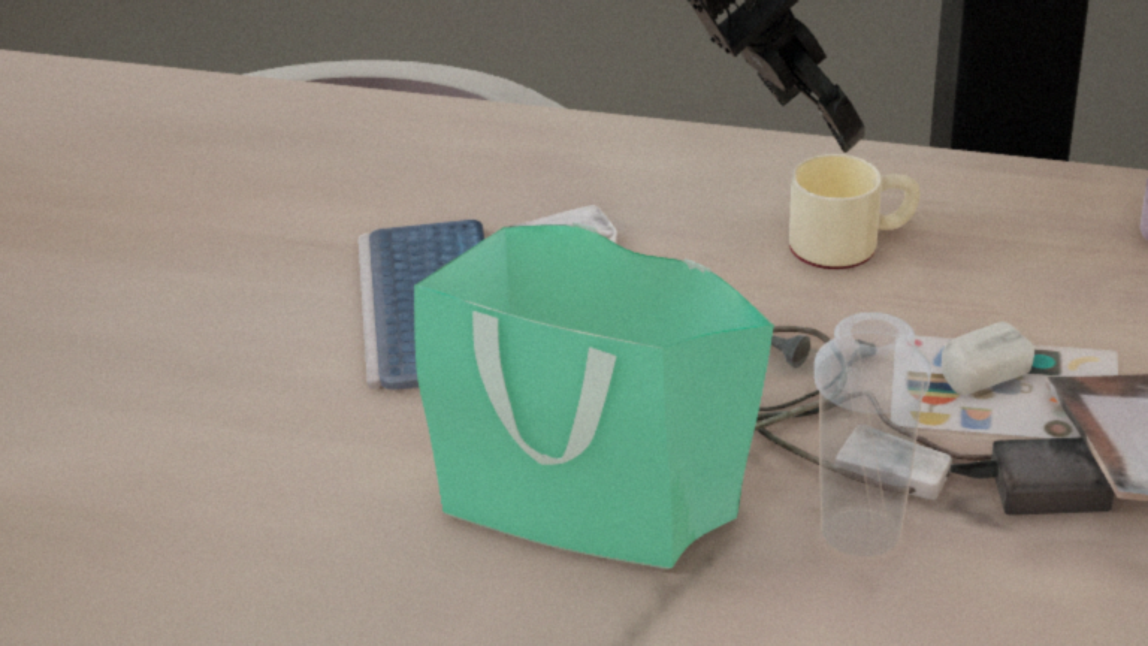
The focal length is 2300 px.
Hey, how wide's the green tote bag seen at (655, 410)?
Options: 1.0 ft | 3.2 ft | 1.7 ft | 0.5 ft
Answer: 1.0 ft
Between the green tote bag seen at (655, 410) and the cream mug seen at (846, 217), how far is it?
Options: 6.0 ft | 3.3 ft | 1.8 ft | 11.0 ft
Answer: 1.8 ft
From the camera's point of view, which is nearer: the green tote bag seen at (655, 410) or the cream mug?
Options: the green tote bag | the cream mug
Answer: the green tote bag
